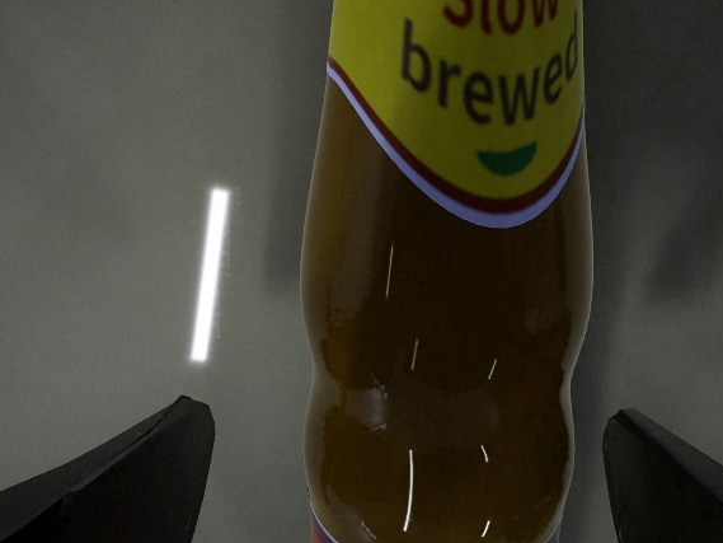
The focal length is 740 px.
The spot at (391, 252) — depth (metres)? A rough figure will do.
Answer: Somewhere near 0.11 metres.
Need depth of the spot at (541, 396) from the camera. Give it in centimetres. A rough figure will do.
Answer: Maybe 12 centimetres.
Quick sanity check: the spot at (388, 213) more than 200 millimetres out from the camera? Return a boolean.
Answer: False
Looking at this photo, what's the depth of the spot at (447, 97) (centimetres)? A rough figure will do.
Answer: Maybe 10 centimetres.
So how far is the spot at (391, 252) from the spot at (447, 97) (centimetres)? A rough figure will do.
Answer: Roughly 2 centimetres in a straight line.
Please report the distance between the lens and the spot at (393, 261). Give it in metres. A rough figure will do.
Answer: 0.11 metres from the camera.
